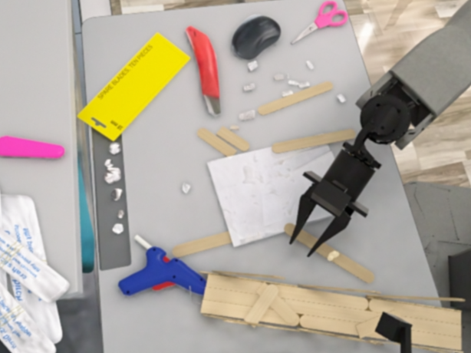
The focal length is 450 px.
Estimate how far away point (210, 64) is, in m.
0.822
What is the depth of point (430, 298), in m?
0.616
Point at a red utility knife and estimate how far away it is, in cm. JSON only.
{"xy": [205, 57], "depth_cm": 82.5}
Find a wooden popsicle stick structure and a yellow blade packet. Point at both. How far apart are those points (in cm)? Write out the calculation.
Wooden popsicle stick structure: pixel (364, 310), depth ≈ 68.1 cm
Yellow blade packet: pixel (156, 54), depth ≈ 83.5 cm
Difference across the image ≈ 54.6 cm
Depth difference = 83.5 - 68.1 = 15.4 cm
Straight-line distance = √(difference across the image² + depth difference²) = √(54.6² + 15.4²) = 56.7 cm
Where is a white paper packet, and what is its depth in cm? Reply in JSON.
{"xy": [1, 306], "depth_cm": 52.7}
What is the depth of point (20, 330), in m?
0.520
